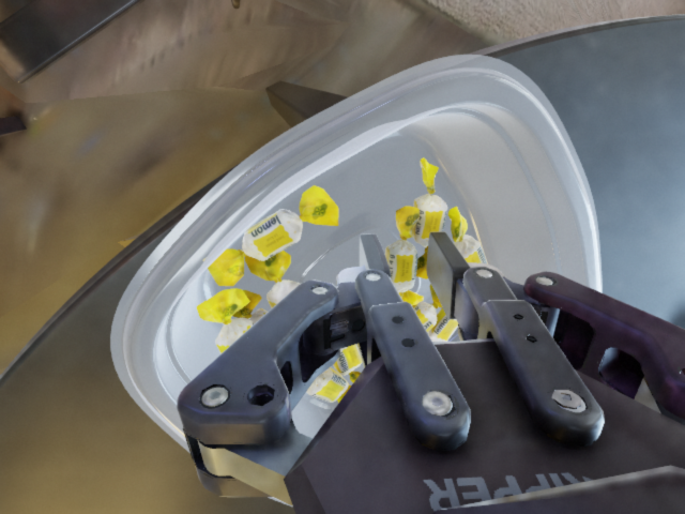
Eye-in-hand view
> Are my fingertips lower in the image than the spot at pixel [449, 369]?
No.
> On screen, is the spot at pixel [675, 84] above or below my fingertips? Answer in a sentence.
The spot at pixel [675, 84] appears above the fingertips in the picture.
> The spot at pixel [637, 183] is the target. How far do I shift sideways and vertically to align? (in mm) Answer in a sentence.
In the wrist camera view, aligning the jaws with the spot at pixel [637, 183] takes a move of 141 mm right and 16 mm up.
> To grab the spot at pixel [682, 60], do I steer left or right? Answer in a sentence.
The lateral correction needed for the spot at pixel [682, 60] is to the right.
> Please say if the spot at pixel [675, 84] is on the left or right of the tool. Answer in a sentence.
For alignment with the spot at pixel [675, 84], the direction of travel is right.
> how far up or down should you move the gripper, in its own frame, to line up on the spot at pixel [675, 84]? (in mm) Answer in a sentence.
The TCP, moving up or down in the tool frame to center on the spot at pixel [675, 84], needs to go 67 mm up.
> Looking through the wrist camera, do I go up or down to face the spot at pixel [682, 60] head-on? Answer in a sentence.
For the jaws to point directly at the spot at pixel [682, 60], the camera frame direction is up.
